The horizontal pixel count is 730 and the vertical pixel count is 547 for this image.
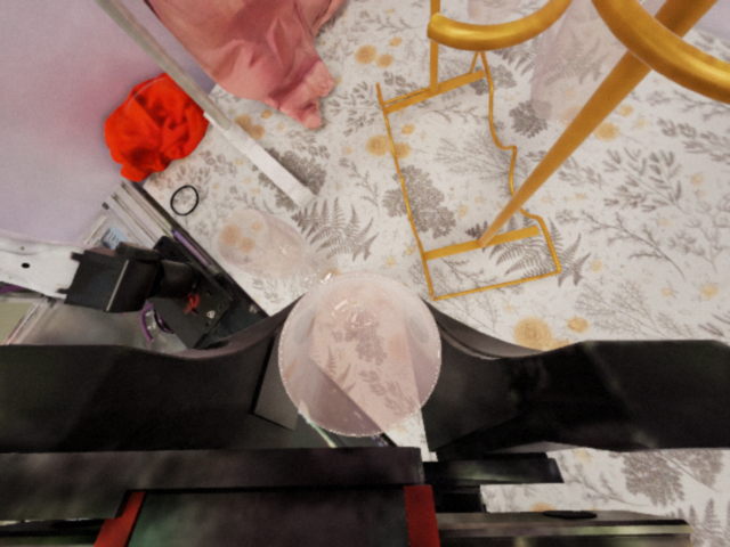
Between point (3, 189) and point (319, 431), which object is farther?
point (3, 189)

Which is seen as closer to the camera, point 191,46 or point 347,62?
point 191,46

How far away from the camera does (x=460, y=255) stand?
0.365 meters

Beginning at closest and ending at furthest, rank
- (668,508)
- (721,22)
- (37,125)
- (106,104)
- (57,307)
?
1. (668,508)
2. (721,22)
3. (37,125)
4. (106,104)
5. (57,307)

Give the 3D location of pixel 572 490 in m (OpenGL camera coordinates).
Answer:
(0.249, -0.261, -0.300)

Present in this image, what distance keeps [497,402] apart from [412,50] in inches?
22.12

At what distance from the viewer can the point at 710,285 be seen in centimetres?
30.0

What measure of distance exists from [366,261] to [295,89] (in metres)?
0.332

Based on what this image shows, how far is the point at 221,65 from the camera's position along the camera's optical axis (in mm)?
356

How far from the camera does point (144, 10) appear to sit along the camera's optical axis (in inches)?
16.55

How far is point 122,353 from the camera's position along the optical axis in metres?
0.033

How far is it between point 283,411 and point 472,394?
0.230 ft

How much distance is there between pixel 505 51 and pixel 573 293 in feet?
1.269

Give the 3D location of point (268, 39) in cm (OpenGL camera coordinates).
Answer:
(-14.4, 35.0, -37.3)

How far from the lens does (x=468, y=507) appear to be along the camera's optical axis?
5.3 centimetres

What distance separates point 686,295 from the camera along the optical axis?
30.3cm

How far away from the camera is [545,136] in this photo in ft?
1.195
